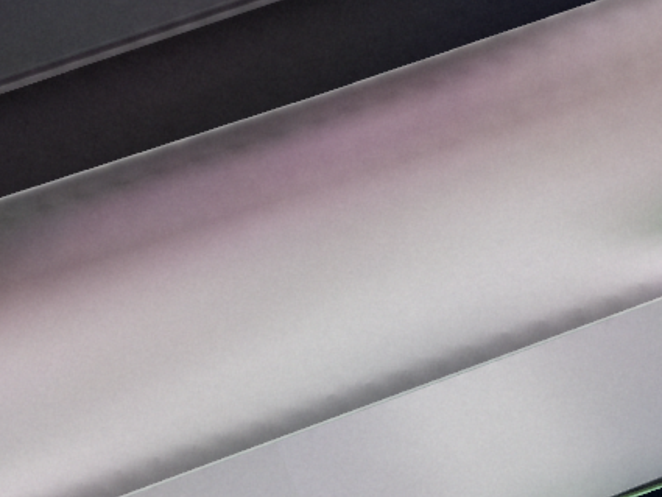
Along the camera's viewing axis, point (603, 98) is 0.201 meters out.
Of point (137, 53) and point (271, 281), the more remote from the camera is point (137, 53).
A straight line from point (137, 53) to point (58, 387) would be 0.106 meters long.
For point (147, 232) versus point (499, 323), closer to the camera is point (147, 232).
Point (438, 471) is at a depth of 0.204 meters.
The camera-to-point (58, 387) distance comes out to 0.193 meters.
